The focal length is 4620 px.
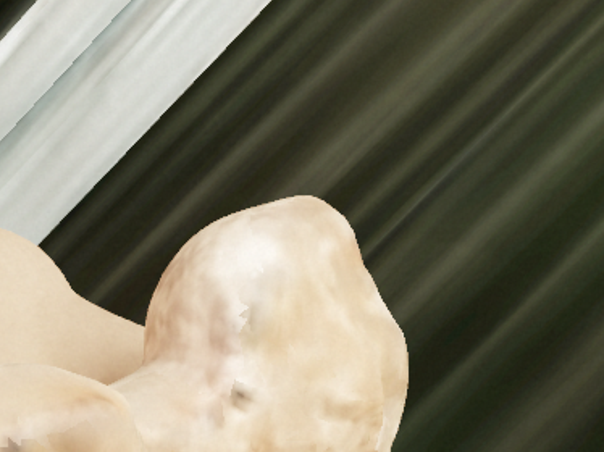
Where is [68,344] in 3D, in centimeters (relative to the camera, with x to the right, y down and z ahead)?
(-7.1, 3.6, 139.6)

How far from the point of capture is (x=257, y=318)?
1.32m

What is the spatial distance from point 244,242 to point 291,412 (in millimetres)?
50

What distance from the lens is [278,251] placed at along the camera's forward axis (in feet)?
4.35

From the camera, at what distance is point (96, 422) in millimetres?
1205

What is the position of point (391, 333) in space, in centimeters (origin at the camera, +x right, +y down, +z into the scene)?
(2.6, 3.1, 135.5)

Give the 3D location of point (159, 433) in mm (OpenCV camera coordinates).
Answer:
(-40, 59, 1303)

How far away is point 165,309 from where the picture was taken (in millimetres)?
1337

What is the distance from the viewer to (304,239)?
1.33 metres

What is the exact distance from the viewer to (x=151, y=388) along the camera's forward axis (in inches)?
51.91

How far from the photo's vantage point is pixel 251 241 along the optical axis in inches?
52.20

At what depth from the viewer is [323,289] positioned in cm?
133.6

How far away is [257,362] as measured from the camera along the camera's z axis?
1.32 m
